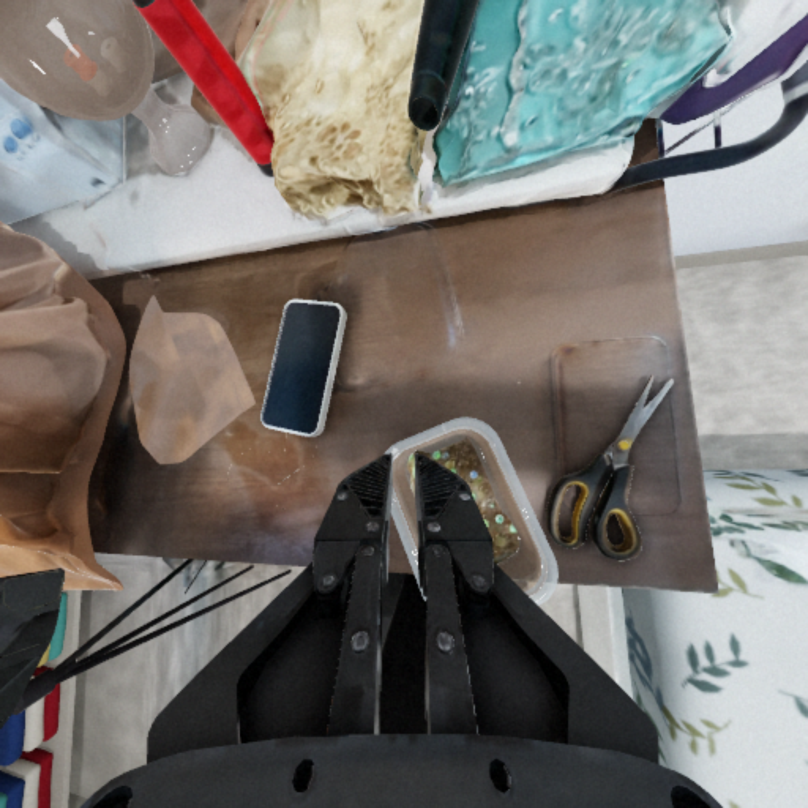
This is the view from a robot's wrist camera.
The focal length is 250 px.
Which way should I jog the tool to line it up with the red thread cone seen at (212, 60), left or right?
left
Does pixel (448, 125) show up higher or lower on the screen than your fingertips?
higher
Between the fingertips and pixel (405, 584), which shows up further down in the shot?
pixel (405, 584)
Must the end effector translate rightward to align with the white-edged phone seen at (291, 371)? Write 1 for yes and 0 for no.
0
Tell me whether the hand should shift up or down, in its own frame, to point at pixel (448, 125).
up
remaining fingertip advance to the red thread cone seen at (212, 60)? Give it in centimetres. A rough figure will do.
11 cm
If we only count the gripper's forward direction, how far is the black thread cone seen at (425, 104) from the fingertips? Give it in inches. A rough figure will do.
5 in
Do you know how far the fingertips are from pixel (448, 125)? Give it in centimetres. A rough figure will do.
29 cm
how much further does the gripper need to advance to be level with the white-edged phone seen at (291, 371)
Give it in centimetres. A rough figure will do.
15 cm
